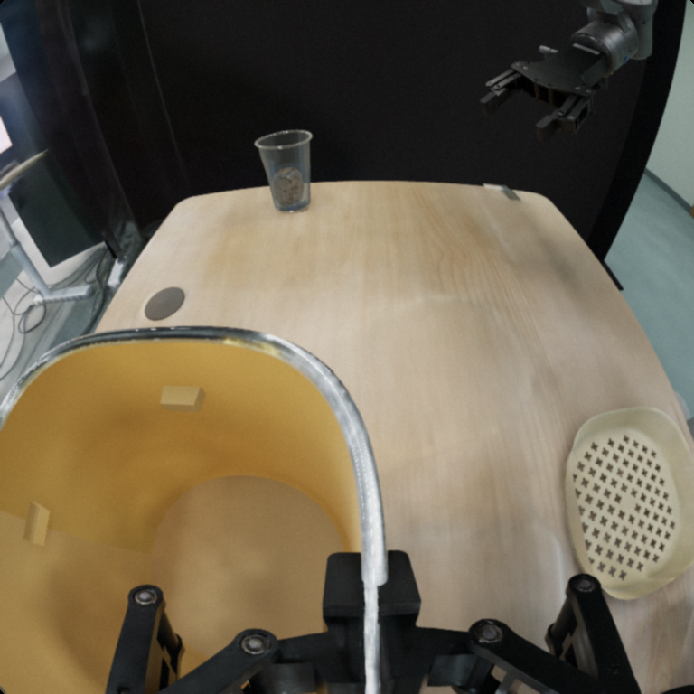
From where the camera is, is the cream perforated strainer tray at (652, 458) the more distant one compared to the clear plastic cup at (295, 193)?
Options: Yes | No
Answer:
No
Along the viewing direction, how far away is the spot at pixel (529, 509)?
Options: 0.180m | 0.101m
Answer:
0.180m
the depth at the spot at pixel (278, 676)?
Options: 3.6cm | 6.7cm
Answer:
3.6cm
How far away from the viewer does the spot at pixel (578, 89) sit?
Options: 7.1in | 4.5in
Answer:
7.1in
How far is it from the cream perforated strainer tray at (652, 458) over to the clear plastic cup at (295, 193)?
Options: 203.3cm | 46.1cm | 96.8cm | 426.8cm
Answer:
46.1cm
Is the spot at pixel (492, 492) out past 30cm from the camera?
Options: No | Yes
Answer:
No
